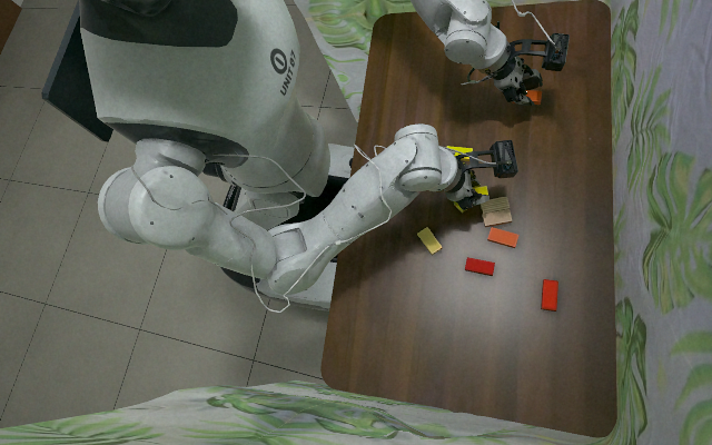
pixel (x=367, y=128)/the light striped wood block located at (x=495, y=207) closer to camera - the light striped wood block located at (x=495, y=207)
Distance (the pale yellow block located at (x=427, y=235), the orange block located at (x=501, y=238)) - 6.3 inches
depth to the orange block located at (x=501, y=238) - 37.1 inches
